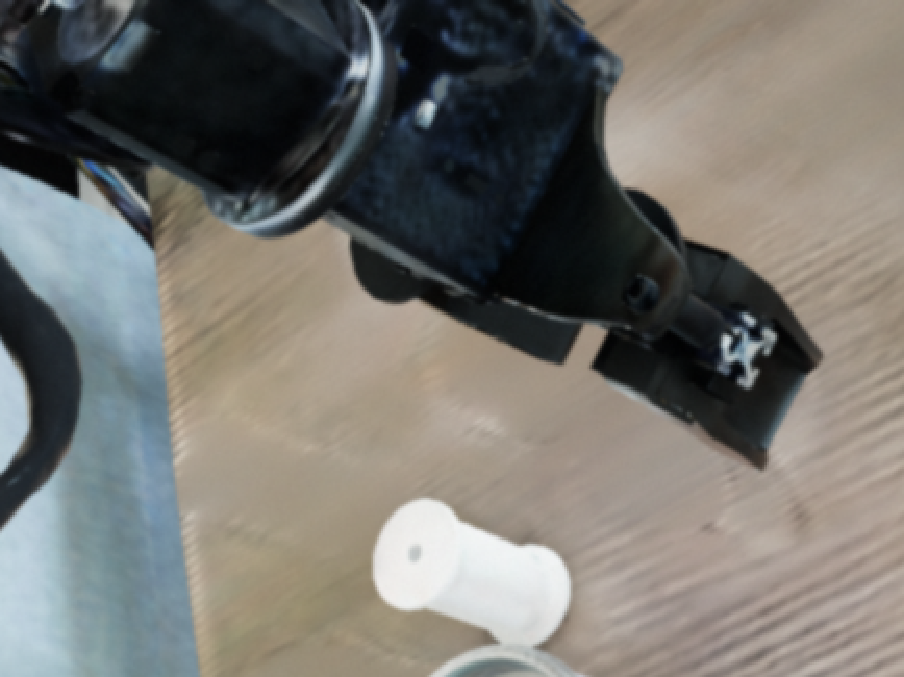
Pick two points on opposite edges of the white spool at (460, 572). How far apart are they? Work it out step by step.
Physical span ≈ 5.7 cm
Edge pixels: (379, 538), (562, 616)
Apparent span = √((562 − 379)² + (616 − 538)²) = 199 px
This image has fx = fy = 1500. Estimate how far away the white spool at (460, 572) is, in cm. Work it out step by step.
Depth = focal length × physical span / apparent span = 1500 × 5.7 / 199 = 43.0 cm
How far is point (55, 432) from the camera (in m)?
0.152
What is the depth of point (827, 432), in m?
0.383
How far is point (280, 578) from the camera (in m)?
0.510
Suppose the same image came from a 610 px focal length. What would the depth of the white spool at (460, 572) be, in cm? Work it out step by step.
Depth = focal length × physical span / apparent span = 610 × 5.7 / 199 = 17.5 cm
